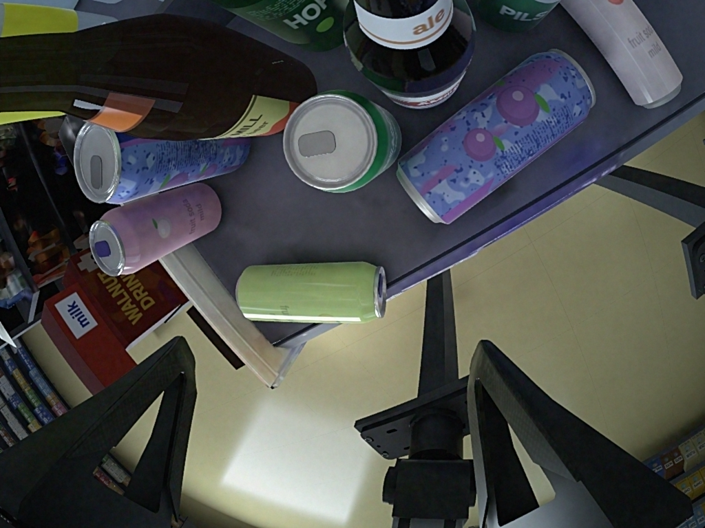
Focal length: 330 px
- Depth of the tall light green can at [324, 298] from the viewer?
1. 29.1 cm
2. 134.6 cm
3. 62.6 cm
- 1.
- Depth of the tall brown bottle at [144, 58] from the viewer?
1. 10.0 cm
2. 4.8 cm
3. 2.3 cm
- 1.
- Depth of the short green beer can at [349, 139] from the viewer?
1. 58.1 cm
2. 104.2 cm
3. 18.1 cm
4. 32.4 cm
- 3.
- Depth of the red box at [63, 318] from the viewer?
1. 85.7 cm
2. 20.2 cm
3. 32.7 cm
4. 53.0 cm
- 1.
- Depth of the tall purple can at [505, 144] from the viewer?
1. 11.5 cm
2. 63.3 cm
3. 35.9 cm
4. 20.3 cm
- 4.
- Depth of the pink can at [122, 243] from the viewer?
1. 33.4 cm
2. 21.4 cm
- 2.
